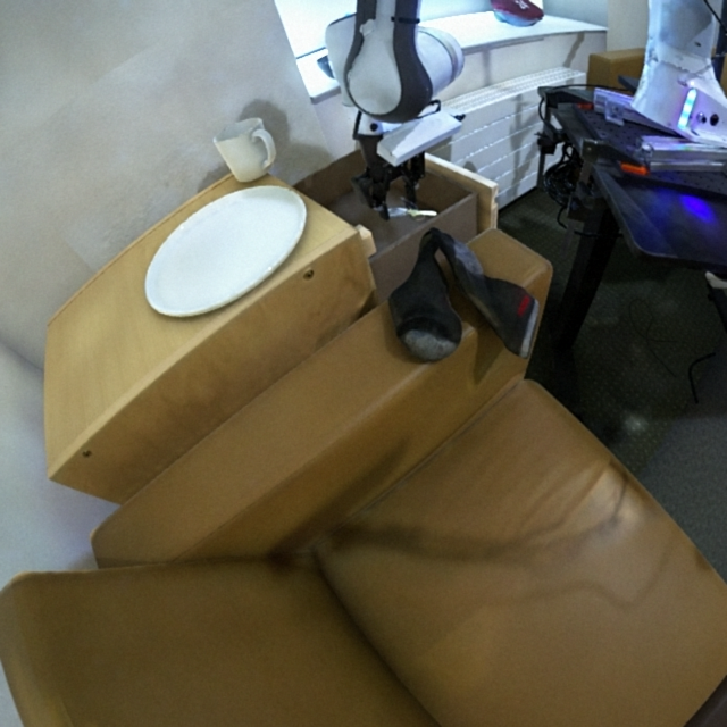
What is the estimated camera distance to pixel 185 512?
1.101 ft

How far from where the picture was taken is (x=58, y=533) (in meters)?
0.454

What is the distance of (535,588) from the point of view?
41.3 cm

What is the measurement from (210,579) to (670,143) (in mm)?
859

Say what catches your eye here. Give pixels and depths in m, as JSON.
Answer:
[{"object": "white plate", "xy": [256, 227], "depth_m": 0.481}, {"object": "white cup", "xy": [256, 155], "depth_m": 0.539}]

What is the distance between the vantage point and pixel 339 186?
0.763 m

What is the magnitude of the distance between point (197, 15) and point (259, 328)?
2.173 feet

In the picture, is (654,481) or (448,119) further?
(654,481)

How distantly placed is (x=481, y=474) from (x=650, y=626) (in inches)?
15.68

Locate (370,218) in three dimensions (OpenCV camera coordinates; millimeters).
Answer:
(15, -304, 718)

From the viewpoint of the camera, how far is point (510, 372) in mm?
544

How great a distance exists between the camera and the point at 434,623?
42.5cm

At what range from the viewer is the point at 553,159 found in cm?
119.1

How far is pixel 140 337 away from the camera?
431mm

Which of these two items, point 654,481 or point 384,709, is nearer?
point 384,709

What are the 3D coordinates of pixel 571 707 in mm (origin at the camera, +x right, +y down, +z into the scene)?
(306, 504, 293)

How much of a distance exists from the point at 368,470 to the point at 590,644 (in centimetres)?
43.8

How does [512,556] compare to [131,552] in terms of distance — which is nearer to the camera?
[131,552]
